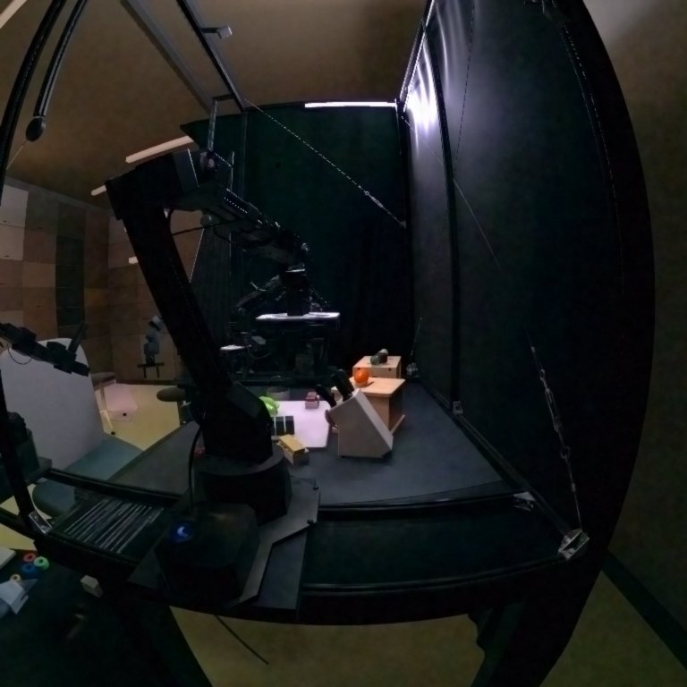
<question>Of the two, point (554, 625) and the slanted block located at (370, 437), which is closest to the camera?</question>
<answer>Point (554, 625).</answer>
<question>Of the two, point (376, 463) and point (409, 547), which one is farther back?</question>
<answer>Point (376, 463).</answer>
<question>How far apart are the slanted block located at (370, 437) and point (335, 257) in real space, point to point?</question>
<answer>982 mm.</answer>
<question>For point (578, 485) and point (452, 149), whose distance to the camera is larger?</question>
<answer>Point (452, 149).</answer>
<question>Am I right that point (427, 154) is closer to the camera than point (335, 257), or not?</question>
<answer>Yes.</answer>
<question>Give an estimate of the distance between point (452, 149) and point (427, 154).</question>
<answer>294 mm.</answer>
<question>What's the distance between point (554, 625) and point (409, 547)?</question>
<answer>287 mm.</answer>
